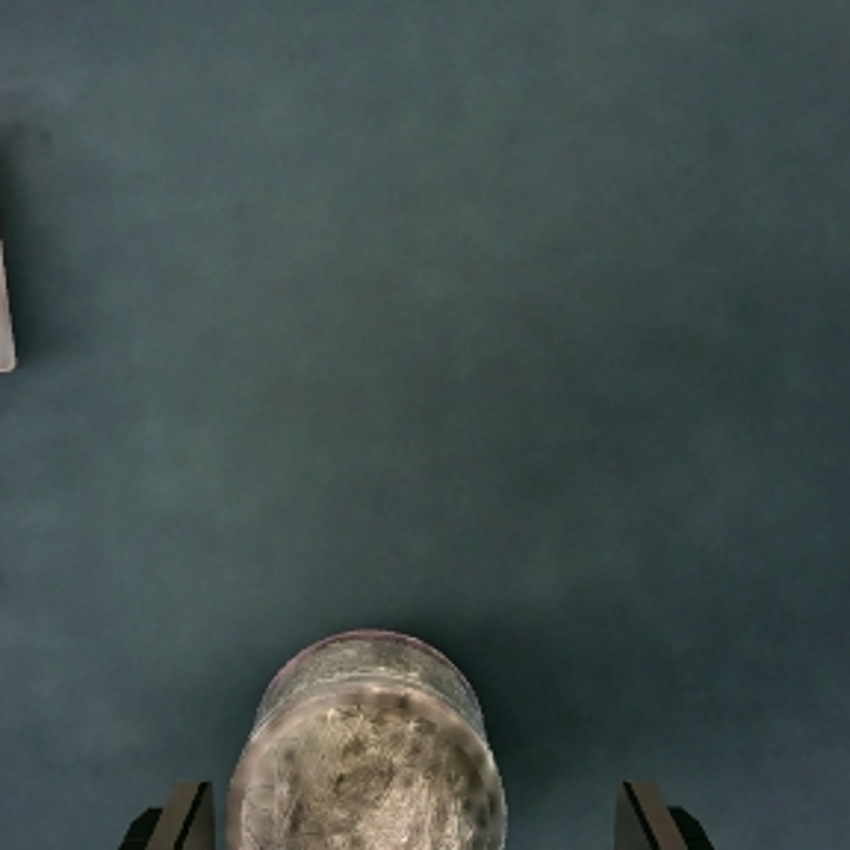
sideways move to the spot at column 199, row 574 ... Left 5 centimeters.
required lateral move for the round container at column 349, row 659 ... Left.
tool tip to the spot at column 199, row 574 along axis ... 3 centimeters.
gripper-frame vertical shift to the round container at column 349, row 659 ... Up 3 centimeters.
